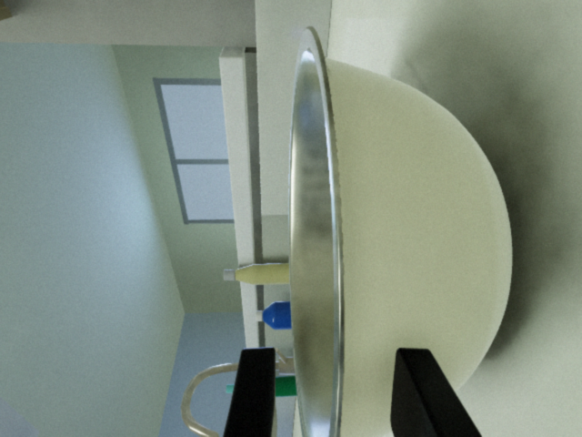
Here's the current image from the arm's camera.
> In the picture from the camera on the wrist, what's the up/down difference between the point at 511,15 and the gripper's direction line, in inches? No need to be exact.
4 inches up
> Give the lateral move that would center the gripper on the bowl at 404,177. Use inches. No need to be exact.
1 inch right
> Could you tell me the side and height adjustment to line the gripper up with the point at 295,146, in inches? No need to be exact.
0 inches left, 2 inches up
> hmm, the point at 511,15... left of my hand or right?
Right
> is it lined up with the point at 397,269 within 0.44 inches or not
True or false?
False
